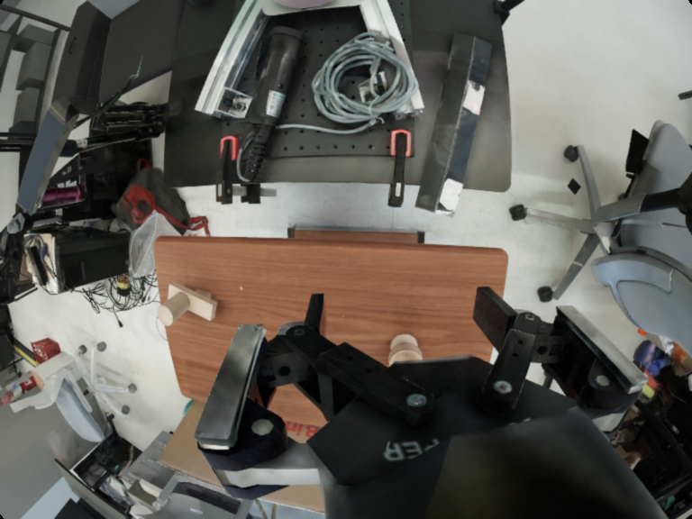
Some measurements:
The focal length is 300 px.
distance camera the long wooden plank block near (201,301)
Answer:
41.7cm
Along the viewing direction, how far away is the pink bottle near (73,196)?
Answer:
74.5cm
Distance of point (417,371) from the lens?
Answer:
9.2cm
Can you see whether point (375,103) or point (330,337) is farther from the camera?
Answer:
point (330,337)
